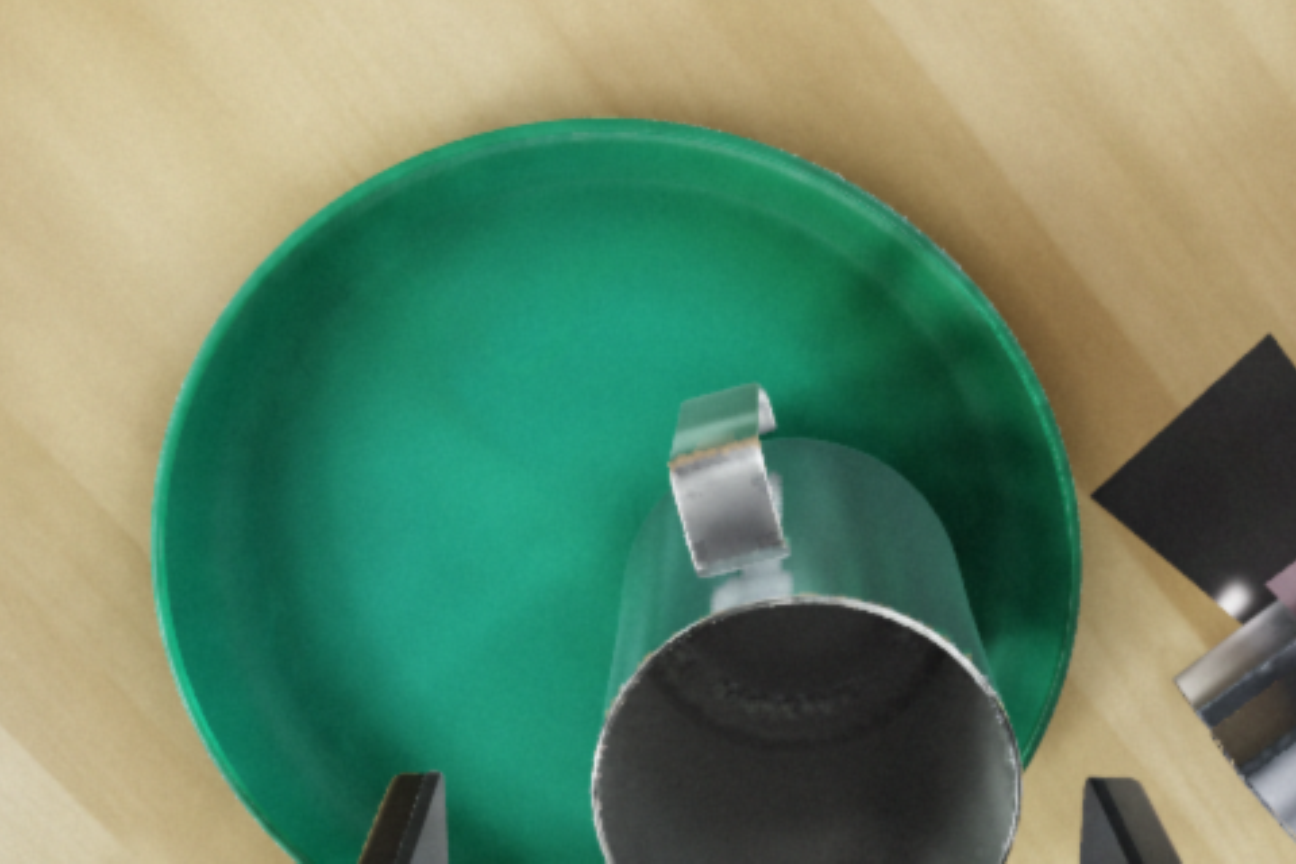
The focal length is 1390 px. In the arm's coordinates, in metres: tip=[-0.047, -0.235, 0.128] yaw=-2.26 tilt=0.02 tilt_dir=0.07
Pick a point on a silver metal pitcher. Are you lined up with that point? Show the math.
Silver metal pitcher: pixel (741, 700)
Spot straight below the gripper: (756, 556)
Offset right in the picture ≈ -0.002 m
Offset up in the picture ≈ -0.033 m
Picture right, in the arm's axes = (cos(yaw), sin(yaw)) = (cos(-2.26), sin(-2.26)) = (-0.636, -0.772)
Picture up, in the arm's axes = (-sin(yaw), cos(yaw)) = (0.772, -0.636)
Move = offset right * picture right + offset up * picture up = -0.002 * (-0.636, -0.772) + (-0.033) * (0.772, -0.636) = (-0.024, 0.023) m
Target = tip + move = (-0.047, -0.235) + (-0.024, 0.023) = (-0.071, -0.212) m
Distance to move = sqrt((-0.024)^2 + 0.023^2) = 0.033 m
Lined up (within 0.02 m)? 0.033 >= 0.02, so no
